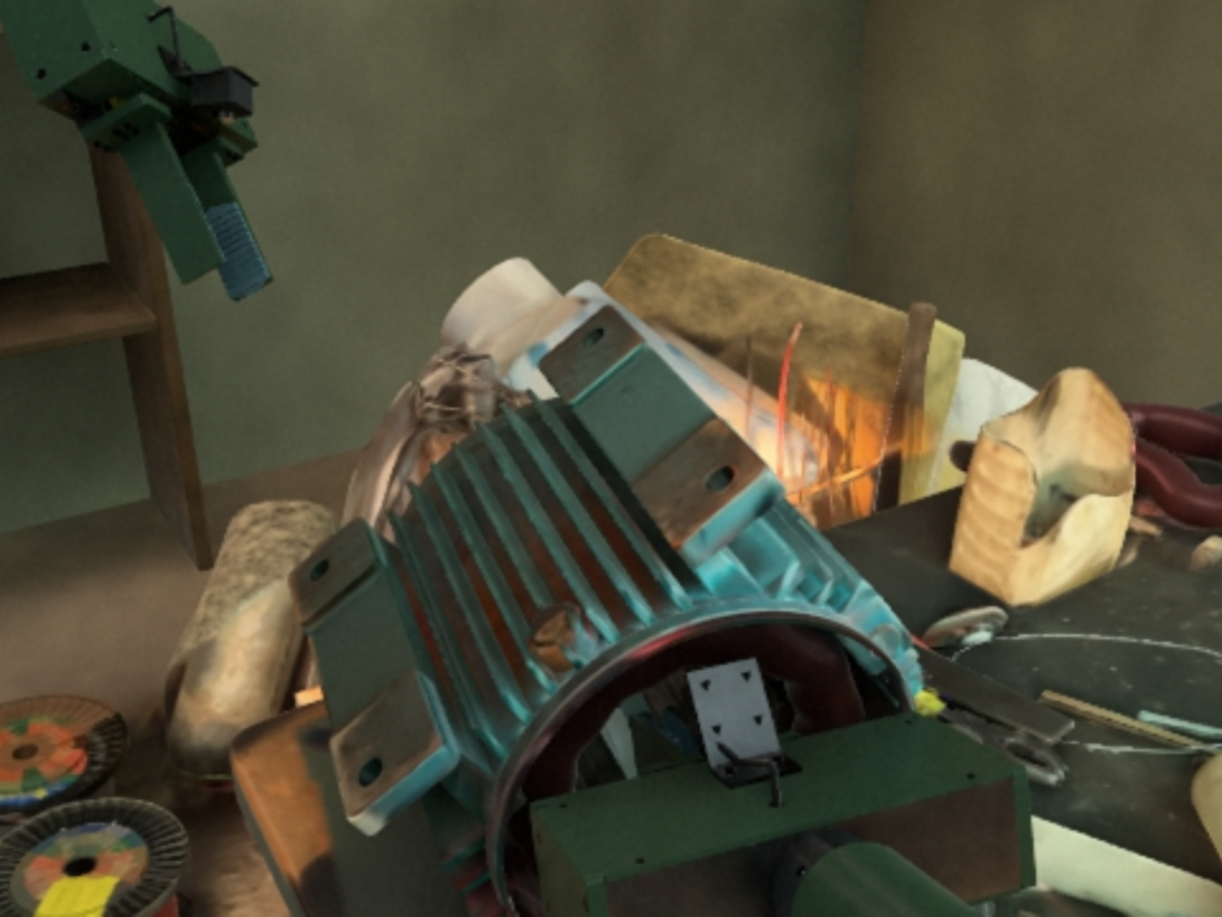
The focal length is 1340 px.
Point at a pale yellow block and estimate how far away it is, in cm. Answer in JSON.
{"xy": [1032, 475], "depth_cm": 79.8}
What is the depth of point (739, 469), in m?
0.480
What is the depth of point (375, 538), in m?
0.610
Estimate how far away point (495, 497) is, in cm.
58.3
